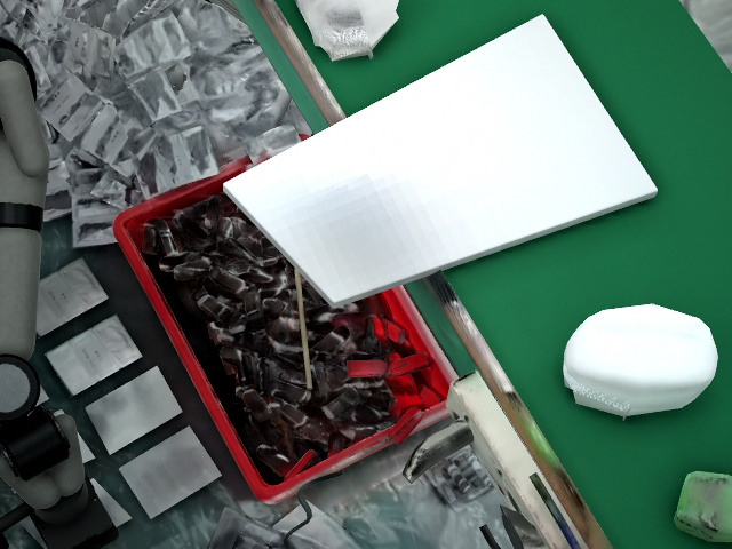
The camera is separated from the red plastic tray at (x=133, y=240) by 1.88 metres.
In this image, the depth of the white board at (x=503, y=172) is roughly 1.36 metres.
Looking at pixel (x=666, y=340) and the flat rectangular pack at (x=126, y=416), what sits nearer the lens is pixel (x=666, y=340).
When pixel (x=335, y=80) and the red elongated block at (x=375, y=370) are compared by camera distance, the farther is the red elongated block at (x=375, y=370).
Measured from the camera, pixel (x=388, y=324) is 1.84 metres away.
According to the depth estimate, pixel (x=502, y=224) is 1.35 metres from the camera.
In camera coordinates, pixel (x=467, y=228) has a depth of 1.34 metres.
